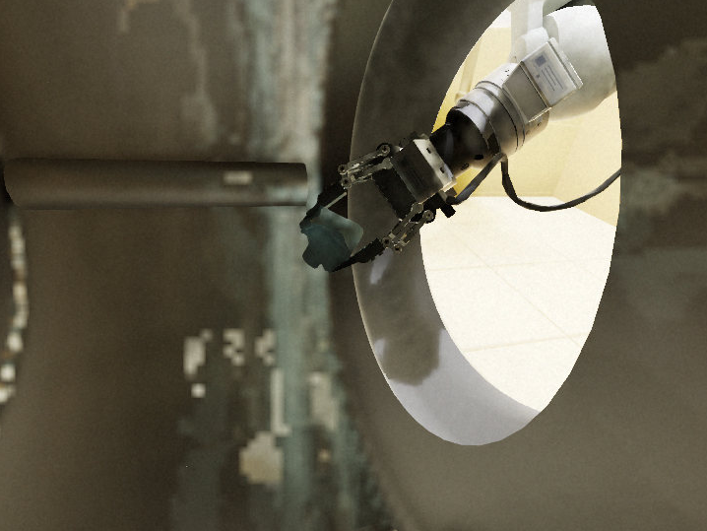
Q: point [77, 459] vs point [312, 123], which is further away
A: point [312, 123]
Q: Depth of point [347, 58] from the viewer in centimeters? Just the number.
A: 35.4
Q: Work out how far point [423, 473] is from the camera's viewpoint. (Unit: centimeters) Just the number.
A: 24.5
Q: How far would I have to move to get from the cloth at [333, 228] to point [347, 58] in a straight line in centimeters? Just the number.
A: 17.7
